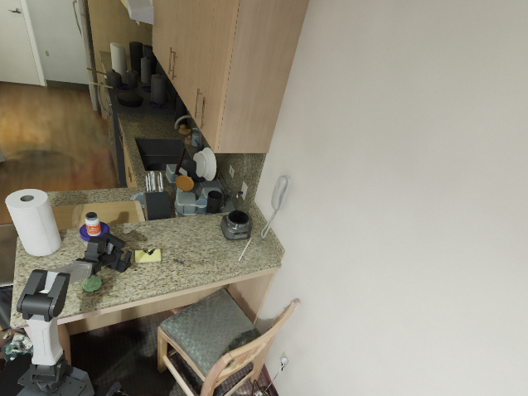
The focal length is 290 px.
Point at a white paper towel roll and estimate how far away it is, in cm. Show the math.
Position in the image: (34, 205)
Edges: (23, 189), (45, 255)
Apparent span = √((45 - 23)² + (255 - 189)²) = 70 px
Physical span ≈ 30.5 cm
Depth = focal length · physical span / apparent span = 290 · 30.5 / 70 = 126.4 cm
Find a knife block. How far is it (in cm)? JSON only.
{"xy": [152, 203], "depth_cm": 172.7}
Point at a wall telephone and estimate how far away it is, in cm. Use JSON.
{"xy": [289, 181], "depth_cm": 152.2}
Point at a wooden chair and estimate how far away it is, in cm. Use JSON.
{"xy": [225, 330], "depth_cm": 167.7}
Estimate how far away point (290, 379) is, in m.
1.849
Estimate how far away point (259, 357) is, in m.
1.925
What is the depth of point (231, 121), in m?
1.457
